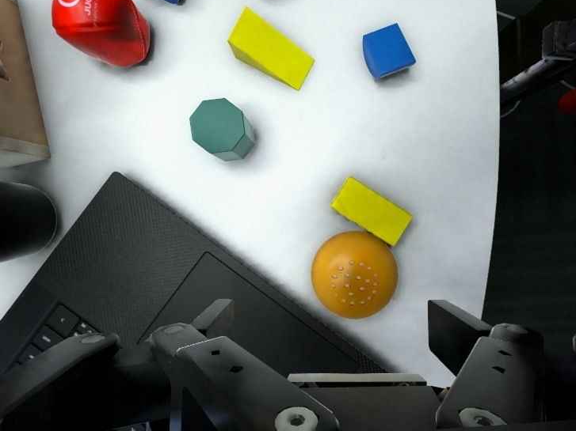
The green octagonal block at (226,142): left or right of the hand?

Pretty sure it's left.

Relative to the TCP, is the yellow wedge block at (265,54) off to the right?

no

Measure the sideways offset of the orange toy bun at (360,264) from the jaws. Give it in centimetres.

My estimate is 3.2 cm to the right.

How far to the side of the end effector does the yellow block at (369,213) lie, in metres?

It comes to 0.040 m to the right.

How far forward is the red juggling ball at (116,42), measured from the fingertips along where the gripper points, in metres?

Looks like 0.056 m.

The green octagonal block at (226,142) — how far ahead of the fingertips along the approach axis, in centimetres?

5.5 cm in the pointing direction.

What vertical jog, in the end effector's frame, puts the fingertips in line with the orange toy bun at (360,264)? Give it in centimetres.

Move the gripper 1.1 cm up.

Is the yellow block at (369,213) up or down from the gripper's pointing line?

Go up.

